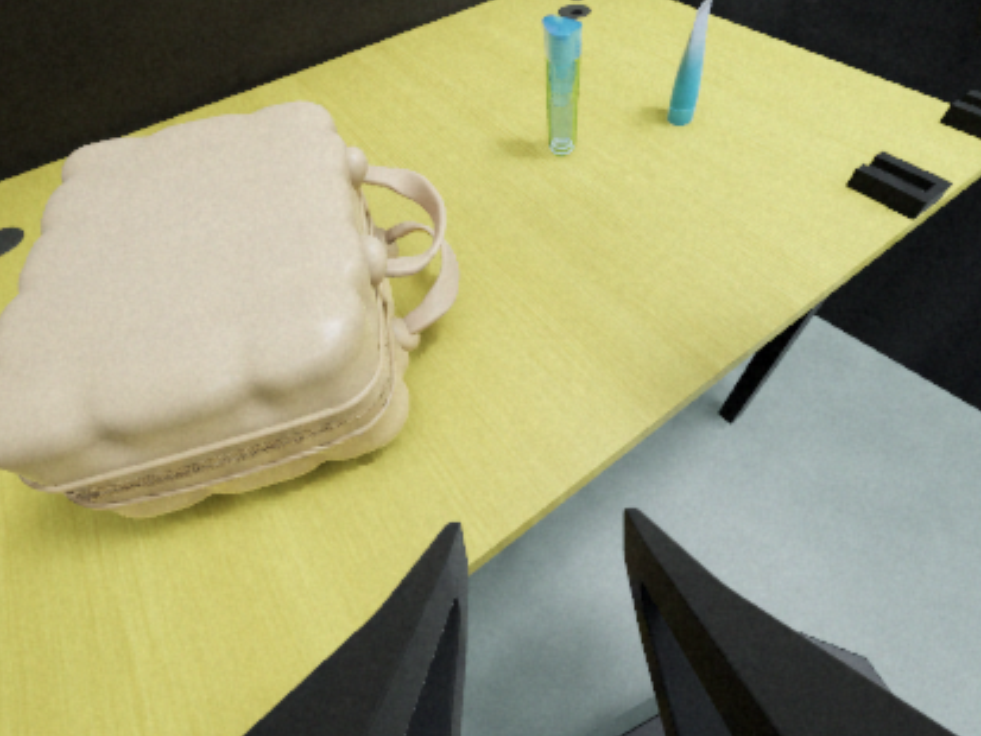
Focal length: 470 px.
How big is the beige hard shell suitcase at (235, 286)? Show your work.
Physical size ≈ 34.3 cm
Opposite edges: (139, 517), (313, 102)
Apparent size = √((313 − 139)² + (517 − 102)²) = 450 px
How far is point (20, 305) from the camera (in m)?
0.287
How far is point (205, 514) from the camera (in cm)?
35.6
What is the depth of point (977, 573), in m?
0.945
